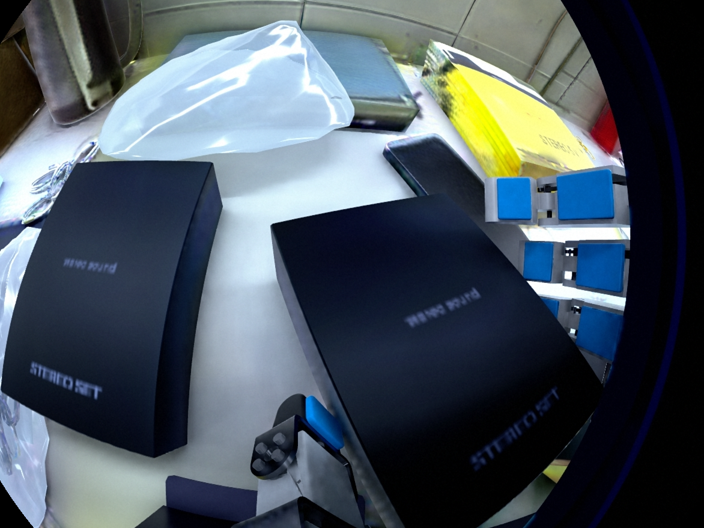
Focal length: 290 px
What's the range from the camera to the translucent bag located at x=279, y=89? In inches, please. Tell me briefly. 7.4 inches from the camera.
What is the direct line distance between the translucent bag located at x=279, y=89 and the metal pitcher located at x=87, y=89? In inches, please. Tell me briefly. ~10.5 inches
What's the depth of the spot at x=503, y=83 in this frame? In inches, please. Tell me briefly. About 11.7 inches from the camera.
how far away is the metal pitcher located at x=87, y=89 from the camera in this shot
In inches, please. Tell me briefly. The metal pitcher located at x=87, y=89 sits about 7.5 inches away.
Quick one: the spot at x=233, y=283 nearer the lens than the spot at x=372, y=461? No.
